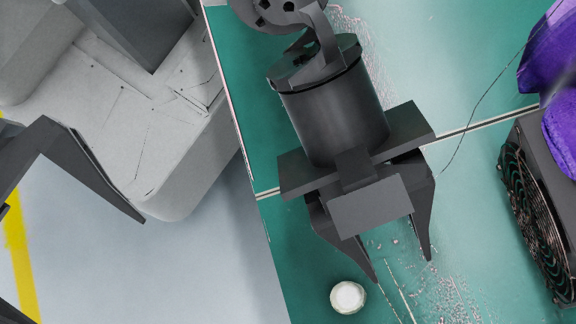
(1) Which is farther from the spot the photo was taken from, the white short cylinder at 352,298 or the black fume fan at 546,220?
Solution: Looks like the white short cylinder.
(2) Please tell me the depth of the point at 360,102 as seen from the camera.
Solution: Depth: 0.458 m.
(3) How much distance separates the camera from the point at 193,263?
Solution: Somewhere near 1.365 m.
(4) how far away is the point at 19,44 from the black fume fan at 546,220
Solution: Estimated: 0.890 m.
(5) Need depth of the point at 41,79 from the camera.
Solution: Maybe 1.215 m.
(6) Check whether the point at 262,292 lies at a greater depth than the point at 284,179. (Y/N)
Solution: Y
(7) Any idea how far the white short cylinder at 352,298 is from the point at 360,102?
Solution: Somewhere around 0.174 m.
